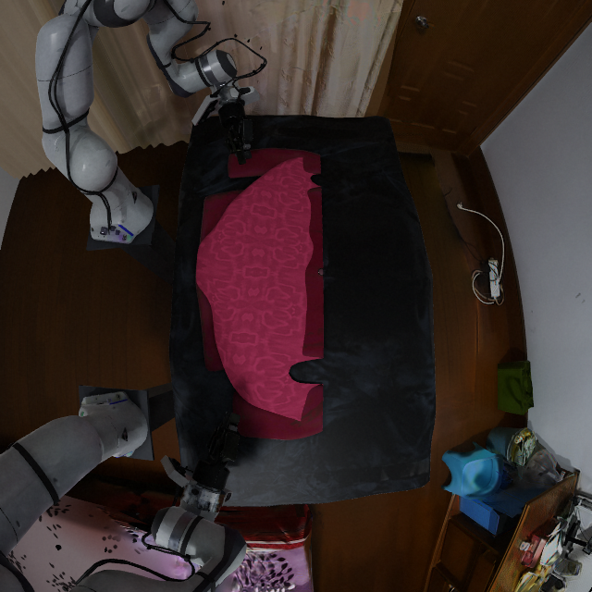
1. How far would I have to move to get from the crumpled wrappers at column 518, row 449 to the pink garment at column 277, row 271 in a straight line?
The crumpled wrappers at column 518, row 449 and the pink garment at column 277, row 271 sit about 1.632 m from each other.
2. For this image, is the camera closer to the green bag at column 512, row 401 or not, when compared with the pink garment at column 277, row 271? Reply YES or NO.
NO
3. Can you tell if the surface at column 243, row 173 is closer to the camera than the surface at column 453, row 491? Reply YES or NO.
YES
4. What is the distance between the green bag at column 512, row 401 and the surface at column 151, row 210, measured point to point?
A straight line from the green bag at column 512, row 401 to the surface at column 151, row 210 would be 2.030 m long.
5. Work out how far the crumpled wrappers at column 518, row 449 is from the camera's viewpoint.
The crumpled wrappers at column 518, row 449 has a depth from the camera of 1.164 m.
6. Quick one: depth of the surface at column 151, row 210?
The surface at column 151, row 210 appears at a camera distance of 0.776 m.
